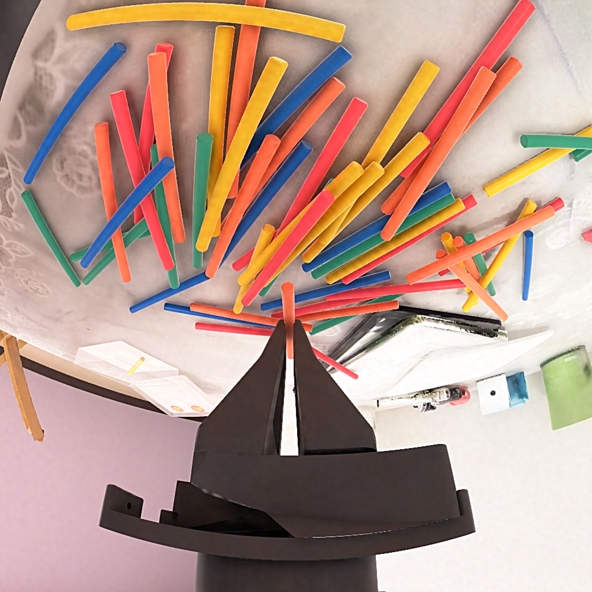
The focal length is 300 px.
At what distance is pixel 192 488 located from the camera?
0.324ft

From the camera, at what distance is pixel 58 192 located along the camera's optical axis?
0.10m

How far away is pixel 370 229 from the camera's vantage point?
11.6 cm

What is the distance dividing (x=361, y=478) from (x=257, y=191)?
0.09 m

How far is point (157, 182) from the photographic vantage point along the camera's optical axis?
82 millimetres

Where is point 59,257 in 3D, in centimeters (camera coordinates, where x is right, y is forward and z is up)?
(-12.7, 12.6, 2.1)

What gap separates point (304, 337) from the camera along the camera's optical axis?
124mm

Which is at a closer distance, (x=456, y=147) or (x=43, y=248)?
(x=456, y=147)

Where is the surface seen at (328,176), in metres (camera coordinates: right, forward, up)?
(0.011, 0.100, 0.042)

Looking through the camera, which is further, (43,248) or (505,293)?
(505,293)

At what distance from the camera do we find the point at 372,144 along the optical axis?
0.287ft

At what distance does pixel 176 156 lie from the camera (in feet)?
0.29

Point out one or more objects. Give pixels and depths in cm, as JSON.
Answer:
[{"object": "orange stick", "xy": [218, 254], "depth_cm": 12.0}, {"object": "green cup", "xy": [569, 379], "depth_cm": 26.9}, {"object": "blue stick", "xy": [296, 155], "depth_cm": 8.7}, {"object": "translucent plastic box", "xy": [156, 390], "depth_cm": 33.2}, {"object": "yellow stick", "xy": [322, 27], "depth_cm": 4.7}]

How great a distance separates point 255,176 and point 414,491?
10.0 centimetres

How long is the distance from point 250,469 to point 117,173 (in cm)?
10.9

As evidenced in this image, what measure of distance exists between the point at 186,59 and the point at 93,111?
3.7 centimetres

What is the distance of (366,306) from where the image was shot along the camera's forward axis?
165 millimetres

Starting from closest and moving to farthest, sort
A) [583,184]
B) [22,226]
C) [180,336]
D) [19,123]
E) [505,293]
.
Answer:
1. [19,123]
2. [583,184]
3. [22,226]
4. [505,293]
5. [180,336]
